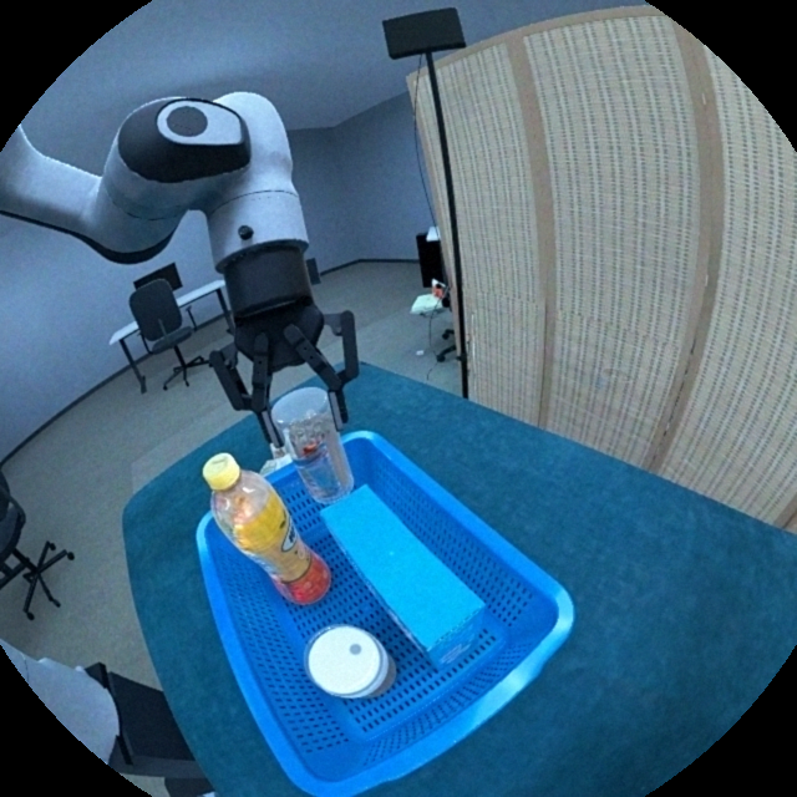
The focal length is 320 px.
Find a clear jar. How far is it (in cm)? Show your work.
Pixel: (319, 462)
Edges: (296, 469), (344, 451)
Apparent span = sqrt((344 - 296)**2 + (469 - 451)**2) = 51 px
Physical span ~ 5.0 cm
Depth = focal length * physical span / apparent span = 320 * 5.0 / 51 = 31.4 cm
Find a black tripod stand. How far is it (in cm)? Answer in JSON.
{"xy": [415, 33], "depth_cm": 46.9}
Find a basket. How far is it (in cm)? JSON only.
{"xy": [547, 600], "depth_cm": 21.0}
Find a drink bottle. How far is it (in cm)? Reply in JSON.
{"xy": [274, 551], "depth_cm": 26.1}
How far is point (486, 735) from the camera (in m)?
0.177
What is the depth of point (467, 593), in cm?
19.9
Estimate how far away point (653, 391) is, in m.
0.749
